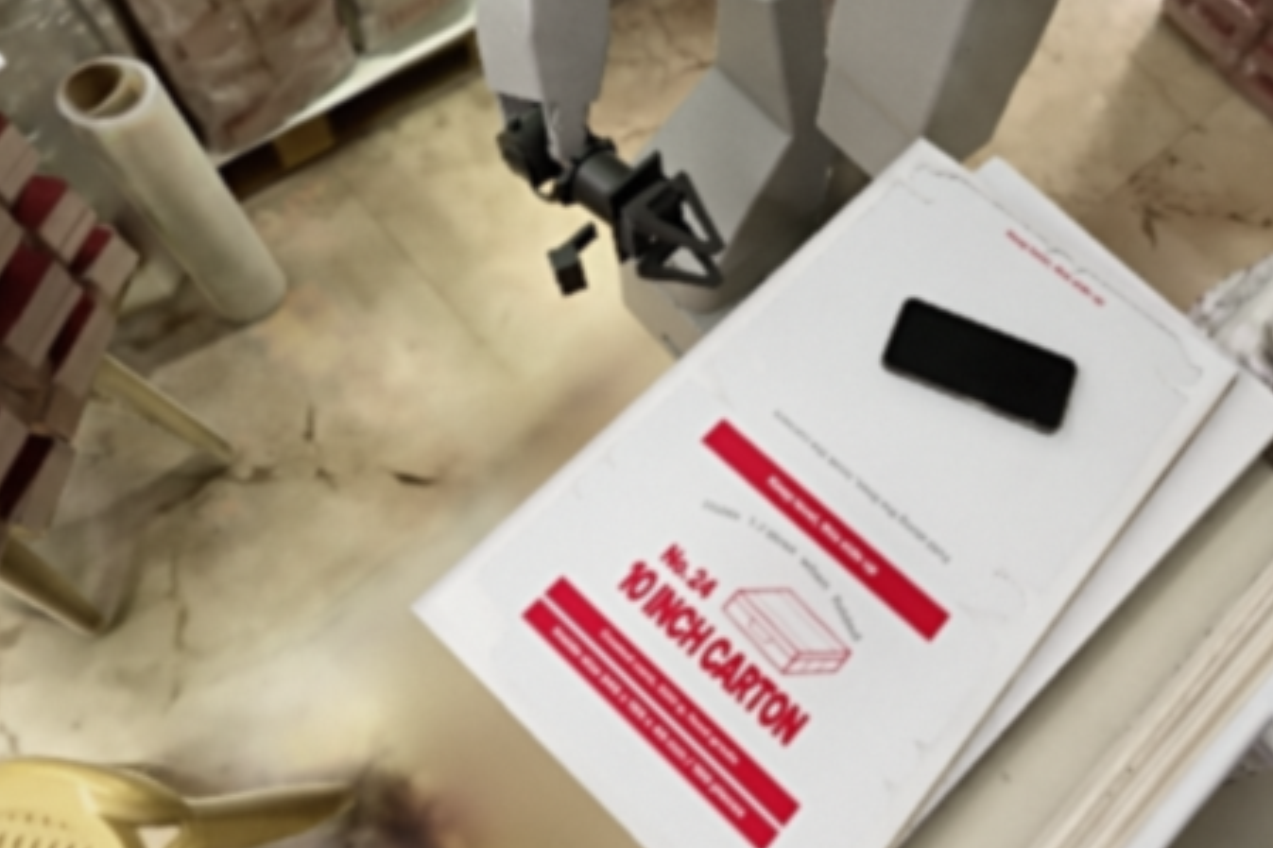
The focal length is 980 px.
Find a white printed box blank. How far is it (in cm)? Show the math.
Location: (783, 554)
Edges: (612, 782), (1027, 229)
Size in the image = sqrt((1027 - 612)**2 + (782 - 229)**2) = 691 px
Real size ~ 61.4 cm
Depth = focal length * real size / size in the image = 980 * 61.4 / 691 = 87.1 cm
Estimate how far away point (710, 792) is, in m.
0.712
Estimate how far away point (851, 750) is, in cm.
73.4
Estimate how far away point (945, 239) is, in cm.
94.9
